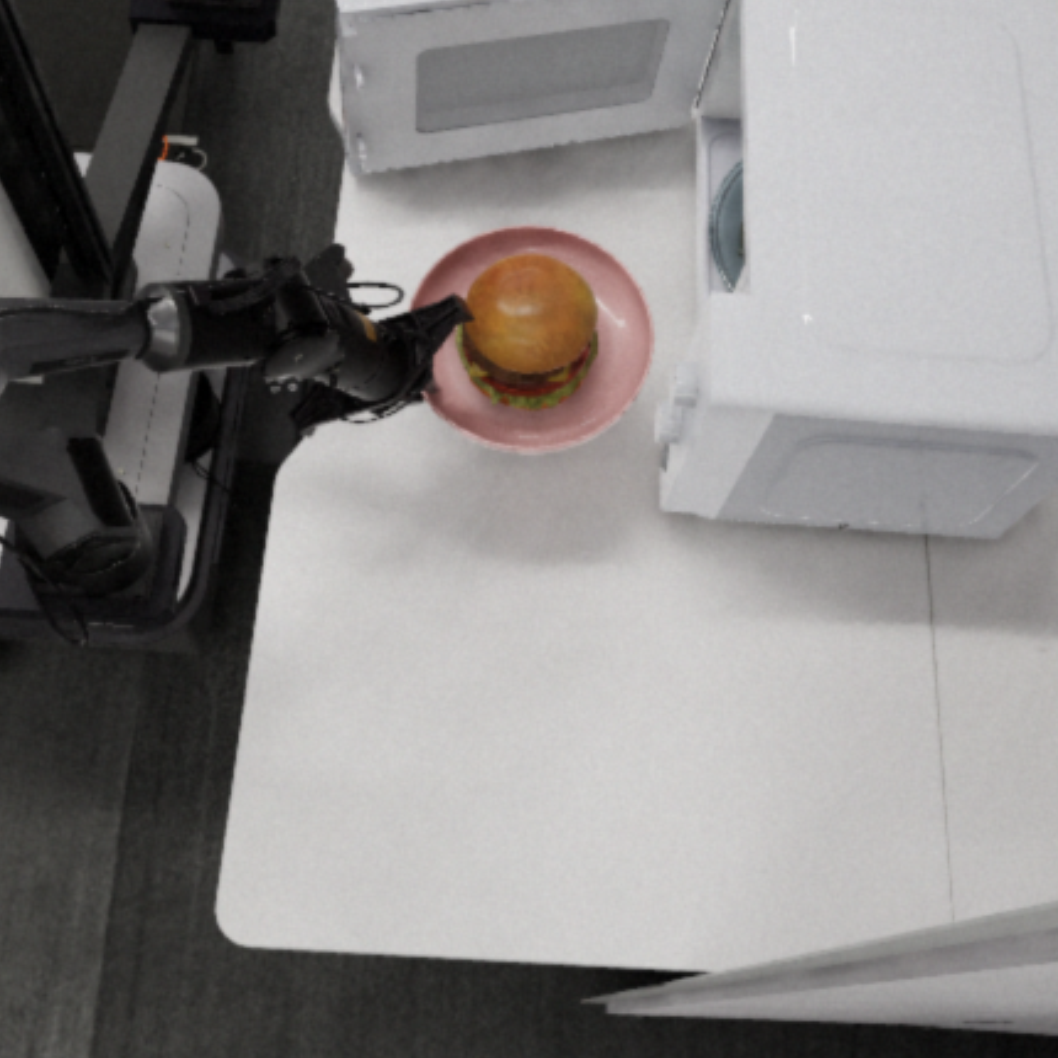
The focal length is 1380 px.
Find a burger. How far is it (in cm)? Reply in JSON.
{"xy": [549, 340], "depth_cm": 107.4}
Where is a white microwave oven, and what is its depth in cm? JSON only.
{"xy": [891, 382], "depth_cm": 103.8}
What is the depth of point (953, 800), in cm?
116.6
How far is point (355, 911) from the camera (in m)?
1.09
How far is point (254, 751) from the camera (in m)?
1.13
